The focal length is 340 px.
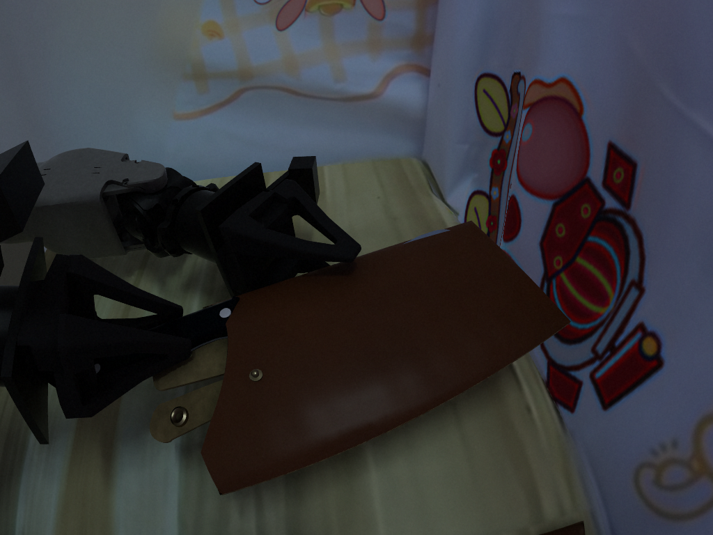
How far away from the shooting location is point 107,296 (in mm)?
160

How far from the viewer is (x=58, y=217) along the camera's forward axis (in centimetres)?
23.6

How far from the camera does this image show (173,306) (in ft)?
0.624

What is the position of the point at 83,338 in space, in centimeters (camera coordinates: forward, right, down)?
(11.8, -12.4, 3.2)

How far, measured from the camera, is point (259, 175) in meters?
0.246

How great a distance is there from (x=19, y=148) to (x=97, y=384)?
5.09 inches

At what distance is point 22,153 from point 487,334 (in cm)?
25.5

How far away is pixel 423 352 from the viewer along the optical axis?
18.0cm

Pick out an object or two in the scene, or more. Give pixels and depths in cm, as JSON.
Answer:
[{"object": "brown leather blade guard", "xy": [279, 355], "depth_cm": 17.6}]

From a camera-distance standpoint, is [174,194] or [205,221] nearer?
[205,221]

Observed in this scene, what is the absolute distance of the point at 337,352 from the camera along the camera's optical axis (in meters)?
0.178

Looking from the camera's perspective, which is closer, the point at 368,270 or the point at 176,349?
the point at 176,349

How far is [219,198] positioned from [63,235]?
20.8 centimetres

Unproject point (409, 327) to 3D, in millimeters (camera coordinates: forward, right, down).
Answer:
(191, 30, 34)

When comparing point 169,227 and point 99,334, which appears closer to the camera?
point 99,334

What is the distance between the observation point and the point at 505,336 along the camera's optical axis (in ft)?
0.610

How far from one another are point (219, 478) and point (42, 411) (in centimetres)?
10.7

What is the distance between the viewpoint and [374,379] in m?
0.168
